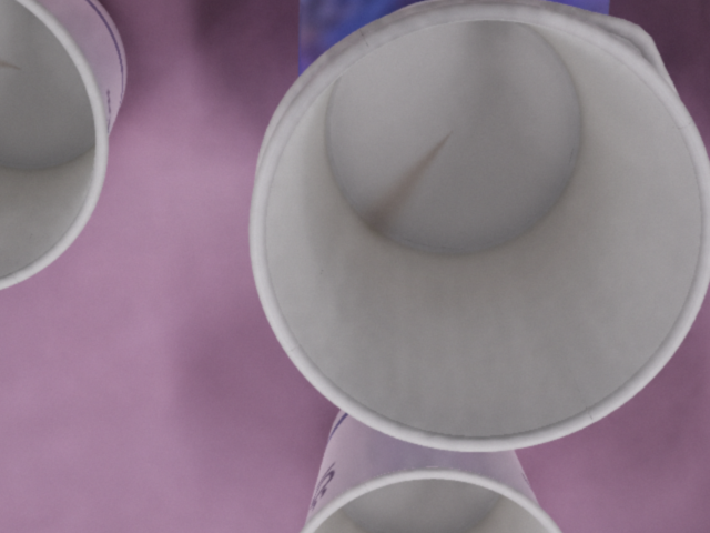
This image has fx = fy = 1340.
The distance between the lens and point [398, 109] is 28.3 cm.
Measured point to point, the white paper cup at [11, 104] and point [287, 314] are 17.7 cm apart.
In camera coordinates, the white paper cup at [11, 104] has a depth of 36.4 cm.
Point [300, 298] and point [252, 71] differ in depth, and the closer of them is point [300, 298].
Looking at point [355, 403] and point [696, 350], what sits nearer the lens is point [355, 403].
